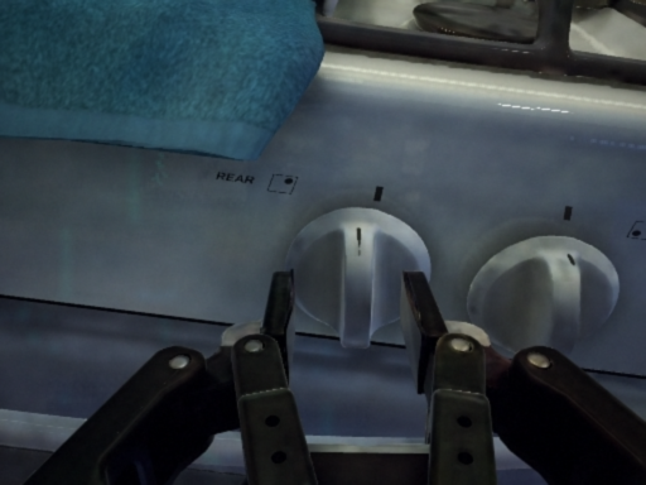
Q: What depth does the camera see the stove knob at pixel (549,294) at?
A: Roughly 0.175m.
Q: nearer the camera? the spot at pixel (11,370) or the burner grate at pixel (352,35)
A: The burner grate at pixel (352,35) is closest.
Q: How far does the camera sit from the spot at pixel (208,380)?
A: Its depth is about 0.121m.
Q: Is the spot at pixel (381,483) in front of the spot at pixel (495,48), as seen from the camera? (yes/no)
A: yes
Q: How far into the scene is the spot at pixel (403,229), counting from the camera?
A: Roughly 0.182m from the viewpoint.
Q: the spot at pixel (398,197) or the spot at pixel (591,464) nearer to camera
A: The spot at pixel (591,464) is nearer.
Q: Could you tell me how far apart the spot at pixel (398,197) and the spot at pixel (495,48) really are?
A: approx 0.081m
